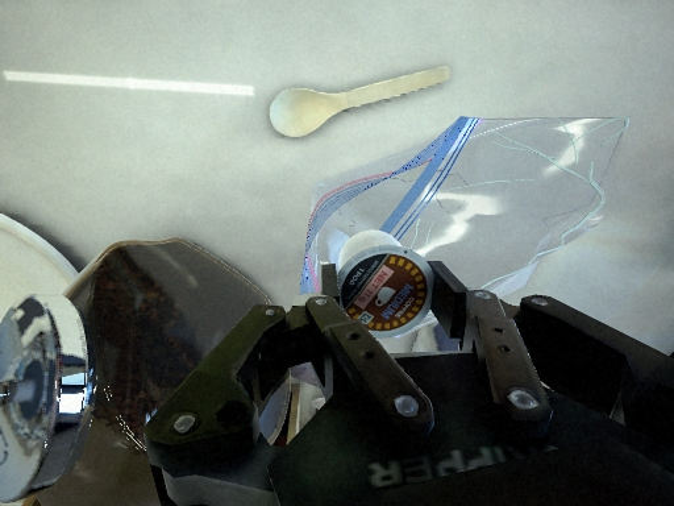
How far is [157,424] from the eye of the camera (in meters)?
0.072

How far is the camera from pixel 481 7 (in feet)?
0.794

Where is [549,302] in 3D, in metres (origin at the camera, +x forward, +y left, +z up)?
(0.121, -0.077, -0.018)

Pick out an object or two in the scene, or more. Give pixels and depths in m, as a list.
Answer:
- cream spoon (304, 119): 0.279 m

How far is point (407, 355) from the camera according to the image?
100mm

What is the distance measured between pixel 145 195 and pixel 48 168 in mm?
85

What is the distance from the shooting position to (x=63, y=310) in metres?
0.218

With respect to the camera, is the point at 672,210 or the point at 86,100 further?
the point at 672,210

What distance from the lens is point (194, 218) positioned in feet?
1.081

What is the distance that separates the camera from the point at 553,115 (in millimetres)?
281

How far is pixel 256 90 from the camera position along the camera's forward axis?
0.886 ft

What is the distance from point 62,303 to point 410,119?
0.293m

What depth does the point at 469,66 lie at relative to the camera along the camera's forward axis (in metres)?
0.262

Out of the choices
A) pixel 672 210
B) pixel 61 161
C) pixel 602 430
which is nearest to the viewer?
pixel 602 430

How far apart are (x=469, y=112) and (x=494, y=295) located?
21.0 centimetres

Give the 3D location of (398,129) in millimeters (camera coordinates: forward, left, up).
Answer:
(286, -53, 106)

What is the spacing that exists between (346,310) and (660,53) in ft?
1.048

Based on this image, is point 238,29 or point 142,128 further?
point 142,128
